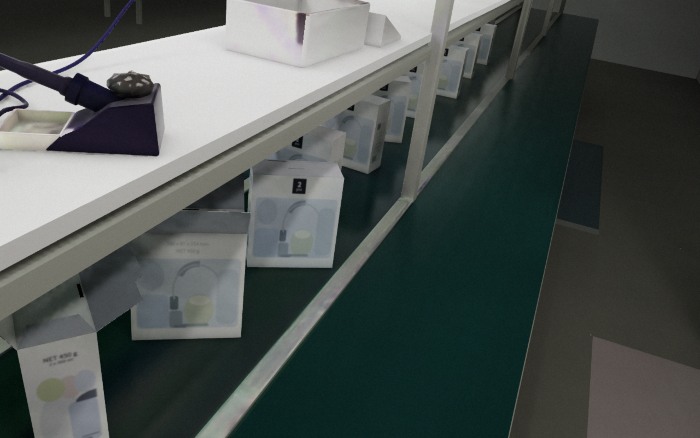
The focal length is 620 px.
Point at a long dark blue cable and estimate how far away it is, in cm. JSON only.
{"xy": [61, 69], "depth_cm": 83.4}
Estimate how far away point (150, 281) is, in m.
1.025
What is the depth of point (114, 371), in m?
1.000
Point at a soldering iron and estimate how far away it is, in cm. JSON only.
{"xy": [50, 79], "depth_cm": 60.5}
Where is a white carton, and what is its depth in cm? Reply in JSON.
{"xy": [285, 198], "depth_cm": 127.1}
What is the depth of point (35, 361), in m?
0.732
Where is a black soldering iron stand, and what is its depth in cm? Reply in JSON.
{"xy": [141, 124], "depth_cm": 61.4}
